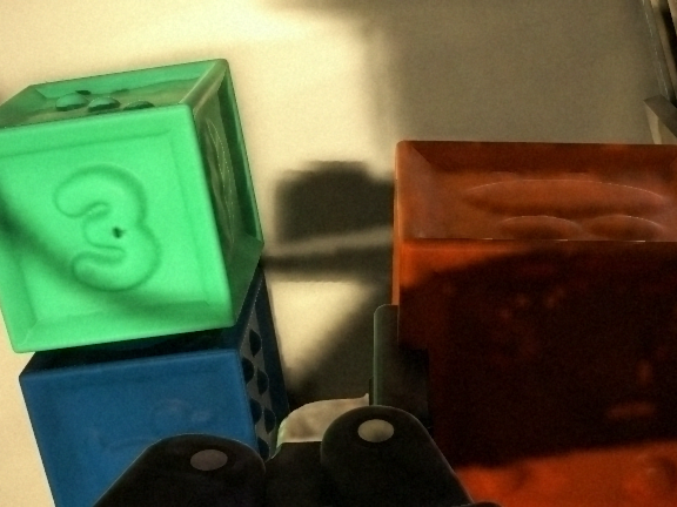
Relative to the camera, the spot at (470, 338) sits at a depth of 15 cm.
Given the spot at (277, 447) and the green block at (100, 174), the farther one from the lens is the green block at (100, 174).
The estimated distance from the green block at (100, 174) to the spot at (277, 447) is 13 cm.
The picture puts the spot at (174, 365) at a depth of 26 cm.
